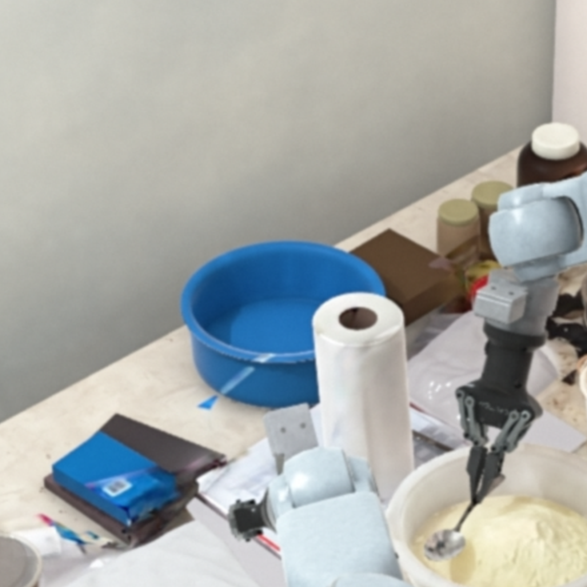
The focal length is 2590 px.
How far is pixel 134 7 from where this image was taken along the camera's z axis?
3174 mm

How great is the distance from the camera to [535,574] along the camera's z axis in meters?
2.719

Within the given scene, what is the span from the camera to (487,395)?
2750 millimetres

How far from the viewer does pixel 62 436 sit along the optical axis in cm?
309.2

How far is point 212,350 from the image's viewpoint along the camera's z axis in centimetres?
310.5

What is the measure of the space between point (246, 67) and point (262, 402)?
473 mm

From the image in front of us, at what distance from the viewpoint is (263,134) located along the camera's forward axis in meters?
3.399

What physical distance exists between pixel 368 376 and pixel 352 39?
71.4 centimetres

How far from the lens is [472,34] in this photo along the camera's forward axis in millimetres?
3535

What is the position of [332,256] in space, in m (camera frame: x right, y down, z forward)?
(0.049, -0.046, 3.238)

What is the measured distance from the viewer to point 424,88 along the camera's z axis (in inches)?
139.04

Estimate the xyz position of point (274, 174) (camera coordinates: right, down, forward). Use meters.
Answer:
(-0.026, -0.159, 3.444)
